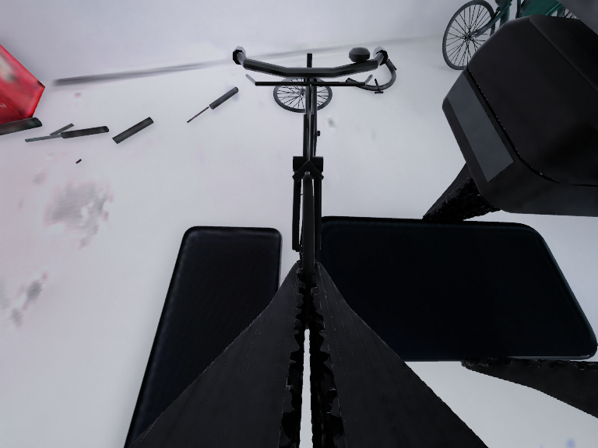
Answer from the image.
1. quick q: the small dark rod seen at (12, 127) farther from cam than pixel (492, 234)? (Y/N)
Y
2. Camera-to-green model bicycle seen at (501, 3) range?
About 24.9 cm
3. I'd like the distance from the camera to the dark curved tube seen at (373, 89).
About 28.1 cm
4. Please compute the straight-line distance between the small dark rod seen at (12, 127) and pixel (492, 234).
About 43.0 cm
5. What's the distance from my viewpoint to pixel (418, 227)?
About 15.2 cm
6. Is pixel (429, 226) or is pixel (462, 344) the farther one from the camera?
Pixel (429, 226)
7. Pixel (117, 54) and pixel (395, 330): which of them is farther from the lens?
Pixel (117, 54)
